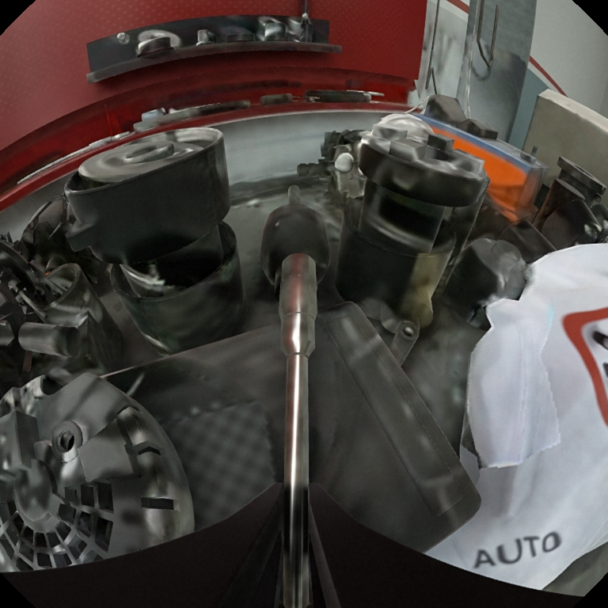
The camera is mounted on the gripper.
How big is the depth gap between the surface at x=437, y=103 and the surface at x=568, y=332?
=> 18.5 cm.
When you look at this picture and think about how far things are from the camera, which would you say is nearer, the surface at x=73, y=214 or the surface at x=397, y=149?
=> The surface at x=397, y=149.
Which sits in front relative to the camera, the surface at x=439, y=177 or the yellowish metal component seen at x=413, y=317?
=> The surface at x=439, y=177.
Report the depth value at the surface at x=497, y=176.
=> 24.1 cm.
